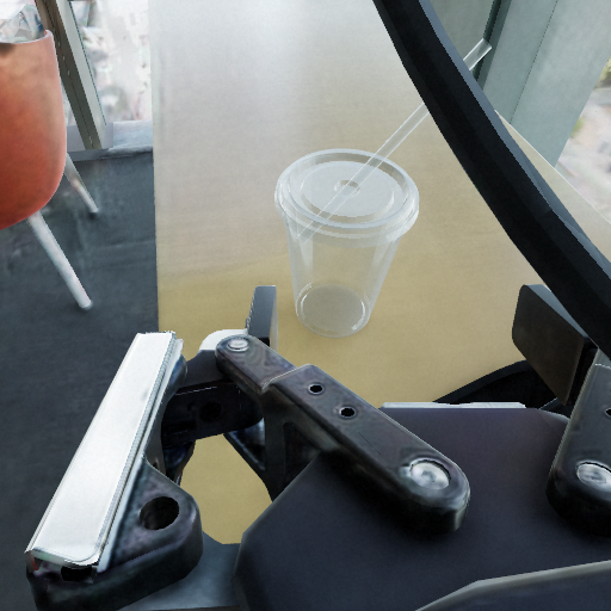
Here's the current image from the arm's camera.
**Question:** Can you see whether the spot at (51, 208) or the spot at (271, 357) is farther from the camera?
**Answer:** the spot at (51, 208)

**Question:** The spot at (541, 608) vs the spot at (297, 582): is the first one nearer the camera? Reply YES or NO.
**Answer:** YES

**Question:** Which object lies further away from the lens, the spot at (26, 326) or the spot at (130, 170)?
**Answer:** the spot at (130, 170)

**Question:** I want to know how far the spot at (24, 183) is from the spot at (541, 608). Use centimeters.
**Answer:** 107.0 centimeters

**Question:** the spot at (24, 183) further than 40 centimeters from cam
Reply YES or NO.
**Answer:** YES

